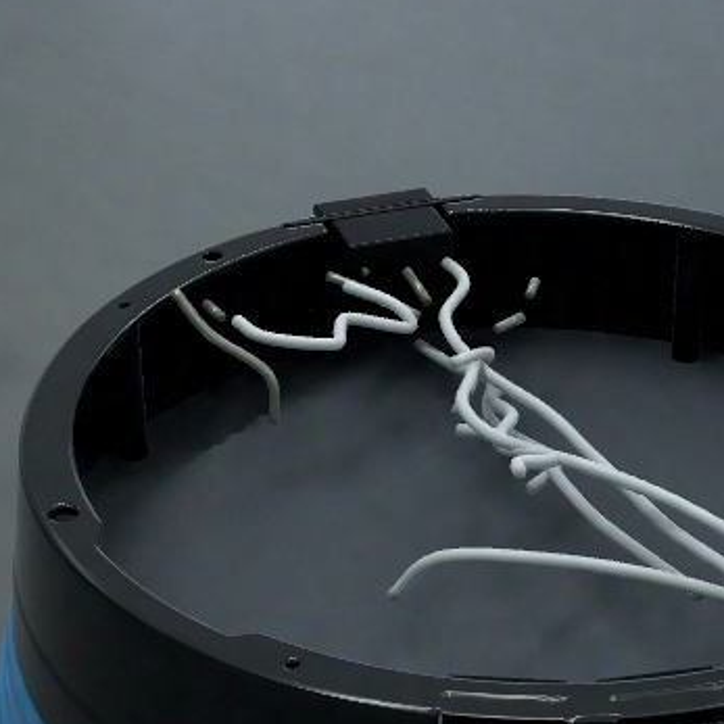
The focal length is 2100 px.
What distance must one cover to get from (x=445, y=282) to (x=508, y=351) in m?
0.033

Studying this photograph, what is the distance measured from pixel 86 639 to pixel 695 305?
0.202 metres

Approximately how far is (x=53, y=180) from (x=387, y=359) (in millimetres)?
227

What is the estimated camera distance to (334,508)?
47.8cm

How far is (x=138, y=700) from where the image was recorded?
38.1 centimetres

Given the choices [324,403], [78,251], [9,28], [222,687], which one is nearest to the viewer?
[222,687]

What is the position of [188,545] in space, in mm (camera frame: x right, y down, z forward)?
(-38, 41, 466)

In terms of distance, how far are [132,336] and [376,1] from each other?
0.432 m

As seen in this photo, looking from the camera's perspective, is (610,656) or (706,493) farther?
(706,493)

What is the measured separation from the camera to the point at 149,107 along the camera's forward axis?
784 millimetres

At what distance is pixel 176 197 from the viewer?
0.711 meters

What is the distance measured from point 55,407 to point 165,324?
0.070 meters

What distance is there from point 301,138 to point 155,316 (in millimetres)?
264

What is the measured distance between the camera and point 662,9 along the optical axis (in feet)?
2.846

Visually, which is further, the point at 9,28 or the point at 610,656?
the point at 9,28

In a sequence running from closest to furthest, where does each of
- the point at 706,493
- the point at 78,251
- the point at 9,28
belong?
the point at 706,493
the point at 78,251
the point at 9,28

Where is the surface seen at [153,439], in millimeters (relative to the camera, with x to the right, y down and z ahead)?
(-50, 19, 507)

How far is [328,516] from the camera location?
1.560ft

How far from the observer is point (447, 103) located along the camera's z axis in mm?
781

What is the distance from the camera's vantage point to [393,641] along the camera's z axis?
434mm

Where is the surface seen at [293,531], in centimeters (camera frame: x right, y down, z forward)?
(-1.5, 3.8, 47.0)

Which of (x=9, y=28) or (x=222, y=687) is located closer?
(x=222, y=687)

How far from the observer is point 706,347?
1.776 feet
